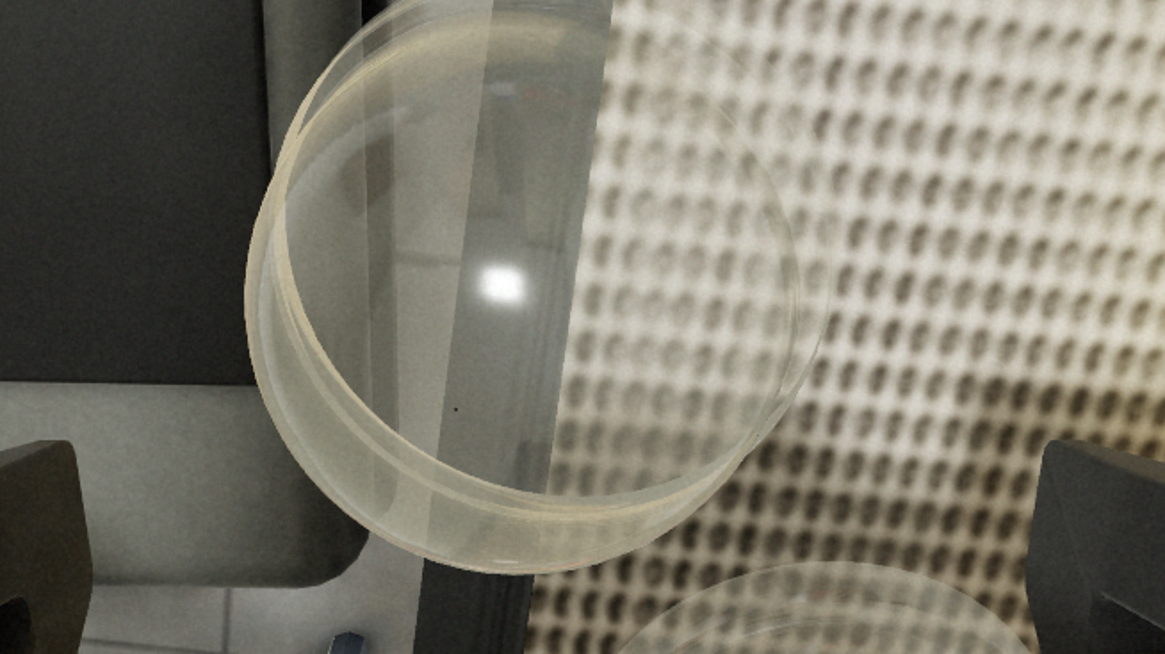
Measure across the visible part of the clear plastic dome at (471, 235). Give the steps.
Real span ≈ 6.1 cm
Opposite edges: (283, 141), (794, 397)
Span in the image = √((794 − 283)² + (397 − 141)²) = 572 px
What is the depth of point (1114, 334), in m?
0.198
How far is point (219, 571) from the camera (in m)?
0.807
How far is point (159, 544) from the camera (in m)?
0.797
